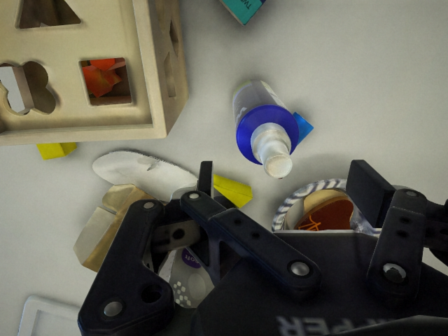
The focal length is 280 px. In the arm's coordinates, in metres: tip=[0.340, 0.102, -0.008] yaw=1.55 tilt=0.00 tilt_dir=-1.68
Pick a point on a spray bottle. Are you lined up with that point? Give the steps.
Spray bottle: at (268, 106)
Spot straight below the gripper: (270, 148)
Gap right in the image ≈ -0.002 m
Gap up in the image ≈ 0.025 m
Image right, in the arm's axes = (cos(yaw), sin(yaw)) = (cos(1.55), sin(1.55)) = (0.021, 1.000)
Image up, in the arm's axes = (-sin(yaw), cos(yaw)) = (-1.000, 0.021)
Move = gap right × image right + gap up × image up = -0.002 × (0.021, 1.000) + 0.025 × (-1.000, 0.021) = (-0.025, -0.001) m
Target = tip + move = (0.340, 0.102) + (-0.025, -0.001) = (0.315, 0.101) m
Distance to move = √((-0.025)² + (-0.001)²) = 0.025 m
Lined up (within 0.02 m)? 0.025 ≥ 0.02, so no
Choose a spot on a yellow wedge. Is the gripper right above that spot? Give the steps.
Yellow wedge: at (234, 194)
Spot straight below the gripper: (270, 148)
Gap right in the image ≈ -0.022 m
Gap up in the image ≈ -0.116 m
Image right, in the arm's axes = (cos(yaw), sin(yaw)) = (cos(1.55), sin(1.55)) = (0.021, 1.000)
Image up, in the arm's axes = (-sin(yaw), cos(yaw)) = (-1.000, 0.021)
Move = gap right × image right + gap up × image up = -0.022 × (0.021, 1.000) + (-0.116) × (-1.000, 0.021) = (0.116, -0.024) m
Target = tip + move = (0.340, 0.102) + (0.116, -0.024) = (0.456, 0.078) m
Distance to move = √(0.116² + (-0.024)²) = 0.118 m
Lined up (within 0.02 m)? 0.118 ≥ 0.02, so no
